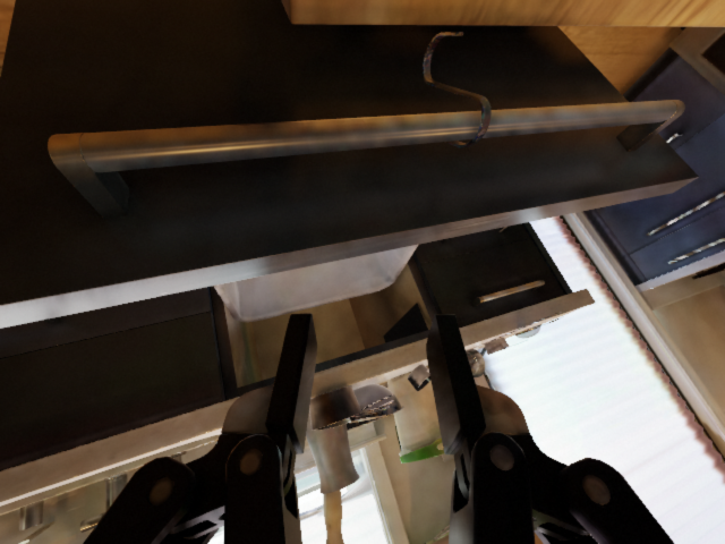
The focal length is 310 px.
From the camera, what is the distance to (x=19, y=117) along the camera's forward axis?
0.14m

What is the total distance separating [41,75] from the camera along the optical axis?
0.15 m

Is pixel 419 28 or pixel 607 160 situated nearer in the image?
pixel 607 160

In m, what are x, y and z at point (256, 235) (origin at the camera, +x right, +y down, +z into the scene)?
(-0.047, -0.016, 0.136)

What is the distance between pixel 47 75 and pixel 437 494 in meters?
1.28

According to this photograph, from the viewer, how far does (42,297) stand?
0.11 metres

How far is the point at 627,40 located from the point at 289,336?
1.85 m

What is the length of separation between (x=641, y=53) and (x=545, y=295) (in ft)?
4.71

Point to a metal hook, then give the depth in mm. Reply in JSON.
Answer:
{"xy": [487, 118], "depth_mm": 145}

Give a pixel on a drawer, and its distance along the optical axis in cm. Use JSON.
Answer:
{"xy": [676, 255], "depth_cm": 142.0}

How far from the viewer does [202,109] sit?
16.2 cm

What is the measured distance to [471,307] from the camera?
642mm

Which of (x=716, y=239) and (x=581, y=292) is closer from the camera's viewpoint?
(x=581, y=292)

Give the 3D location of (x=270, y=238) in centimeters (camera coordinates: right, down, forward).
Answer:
(-4.1, -1.5, 13.6)

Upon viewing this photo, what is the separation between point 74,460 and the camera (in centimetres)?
40.6

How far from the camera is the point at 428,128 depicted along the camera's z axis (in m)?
0.14

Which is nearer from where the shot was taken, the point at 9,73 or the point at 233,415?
the point at 233,415

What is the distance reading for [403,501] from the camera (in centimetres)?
100.0

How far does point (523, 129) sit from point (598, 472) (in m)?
0.15
